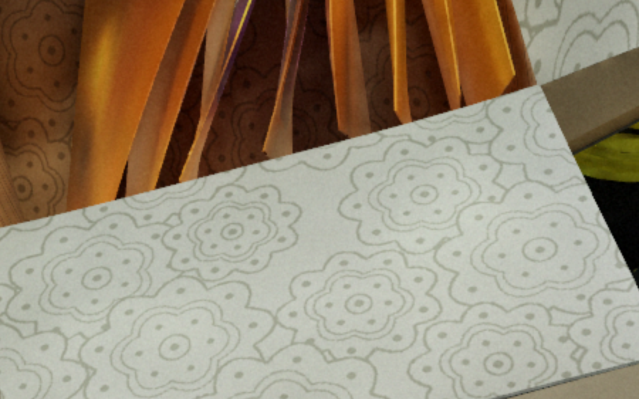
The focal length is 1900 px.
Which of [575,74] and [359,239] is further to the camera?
[575,74]

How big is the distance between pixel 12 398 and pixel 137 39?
93mm

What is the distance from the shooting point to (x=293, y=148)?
1.409ft

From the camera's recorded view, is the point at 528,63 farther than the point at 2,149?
No

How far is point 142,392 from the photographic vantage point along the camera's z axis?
320mm

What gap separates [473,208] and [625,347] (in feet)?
0.138

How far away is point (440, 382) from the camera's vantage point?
311mm

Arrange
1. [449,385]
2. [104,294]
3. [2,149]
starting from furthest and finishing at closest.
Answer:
[2,149], [104,294], [449,385]

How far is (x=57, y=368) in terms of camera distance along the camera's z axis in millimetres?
326

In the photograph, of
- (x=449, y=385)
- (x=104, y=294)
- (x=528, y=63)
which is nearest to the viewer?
(x=449, y=385)

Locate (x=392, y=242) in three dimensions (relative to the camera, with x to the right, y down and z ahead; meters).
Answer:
(0.013, 0.007, 0.335)

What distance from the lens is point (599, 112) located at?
435 millimetres

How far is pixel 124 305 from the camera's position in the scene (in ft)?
1.093

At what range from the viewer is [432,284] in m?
0.327

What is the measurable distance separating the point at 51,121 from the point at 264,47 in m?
0.051

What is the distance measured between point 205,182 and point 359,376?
55mm

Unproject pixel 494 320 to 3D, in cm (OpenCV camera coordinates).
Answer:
(2.9, 2.0, 31.9)

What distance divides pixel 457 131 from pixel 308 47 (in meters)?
0.088

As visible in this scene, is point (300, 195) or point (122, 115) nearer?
point (300, 195)

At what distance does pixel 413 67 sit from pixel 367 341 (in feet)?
0.410

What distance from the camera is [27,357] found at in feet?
1.079

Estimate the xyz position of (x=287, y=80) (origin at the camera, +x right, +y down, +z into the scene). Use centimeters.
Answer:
(-0.6, -2.3, 36.4)

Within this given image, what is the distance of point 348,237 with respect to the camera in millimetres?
337
